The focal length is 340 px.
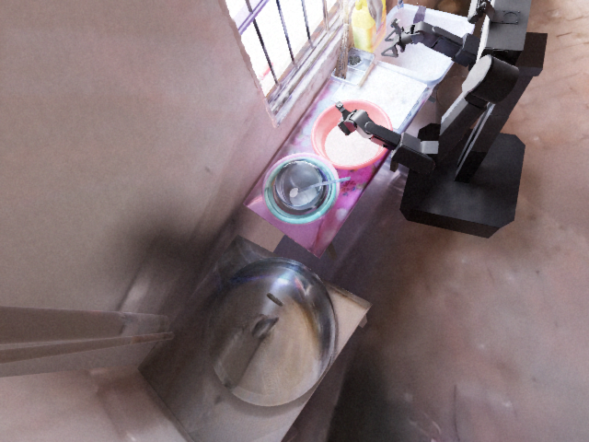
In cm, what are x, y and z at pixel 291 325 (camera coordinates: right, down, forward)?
(-1.3, 42.3, 137.9)

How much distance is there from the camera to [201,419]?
1.428 meters

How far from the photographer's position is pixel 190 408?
1451 millimetres

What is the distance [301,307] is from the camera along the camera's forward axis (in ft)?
4.659

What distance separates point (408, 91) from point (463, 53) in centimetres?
28.3

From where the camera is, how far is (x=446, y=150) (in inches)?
51.11

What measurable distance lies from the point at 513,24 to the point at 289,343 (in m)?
1.360

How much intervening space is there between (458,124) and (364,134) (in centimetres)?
34.5

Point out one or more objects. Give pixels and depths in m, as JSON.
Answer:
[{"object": "enamel basin", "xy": [331, 168], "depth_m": 1.522}, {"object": "yellow plastic jug", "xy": [371, 37], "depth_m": 1.741}, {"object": "large round metal cookware", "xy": [248, 335], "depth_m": 1.373}, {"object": "side table", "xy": [193, 397], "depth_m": 1.464}, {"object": "two-compartment tray", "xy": [351, 79], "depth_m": 1.798}]

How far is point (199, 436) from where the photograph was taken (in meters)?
1.409

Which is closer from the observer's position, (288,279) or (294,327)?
(294,327)

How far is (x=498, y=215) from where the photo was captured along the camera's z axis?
190.6 cm

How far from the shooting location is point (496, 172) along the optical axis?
1.986 meters

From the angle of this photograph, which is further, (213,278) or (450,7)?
(450,7)

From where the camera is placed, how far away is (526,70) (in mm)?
1173

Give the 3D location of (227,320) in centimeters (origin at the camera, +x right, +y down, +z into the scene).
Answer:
(-28.8, 43.0, 146.9)

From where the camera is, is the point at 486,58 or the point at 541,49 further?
the point at 541,49

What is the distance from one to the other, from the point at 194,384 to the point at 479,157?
1.737m
